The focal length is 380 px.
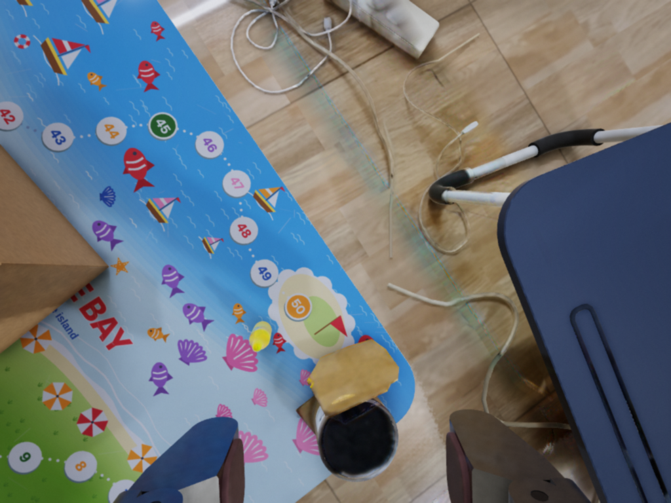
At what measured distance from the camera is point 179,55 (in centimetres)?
28.2

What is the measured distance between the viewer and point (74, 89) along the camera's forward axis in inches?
10.67

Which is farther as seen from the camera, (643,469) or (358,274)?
(358,274)

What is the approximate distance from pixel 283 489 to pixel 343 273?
163 mm

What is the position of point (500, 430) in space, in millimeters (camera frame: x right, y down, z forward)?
(69, 75, 158)

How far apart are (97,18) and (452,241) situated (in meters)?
0.515

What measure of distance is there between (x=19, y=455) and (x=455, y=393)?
53.4cm

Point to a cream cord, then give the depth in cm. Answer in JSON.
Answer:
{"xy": [292, 21], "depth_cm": 58.3}

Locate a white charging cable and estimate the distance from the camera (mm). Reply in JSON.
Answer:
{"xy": [244, 15], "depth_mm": 579}

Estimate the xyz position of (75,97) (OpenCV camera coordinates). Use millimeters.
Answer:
(-185, -109, 271)

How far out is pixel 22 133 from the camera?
0.265 meters

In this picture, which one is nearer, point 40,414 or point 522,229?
point 40,414

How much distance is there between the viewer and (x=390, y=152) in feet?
1.960

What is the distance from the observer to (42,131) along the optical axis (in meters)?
0.267

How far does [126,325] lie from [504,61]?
0.679 metres

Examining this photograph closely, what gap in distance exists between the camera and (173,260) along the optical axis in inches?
10.80

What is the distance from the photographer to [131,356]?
0.267m

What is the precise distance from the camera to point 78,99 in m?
0.271

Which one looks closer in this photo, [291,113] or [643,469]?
[643,469]
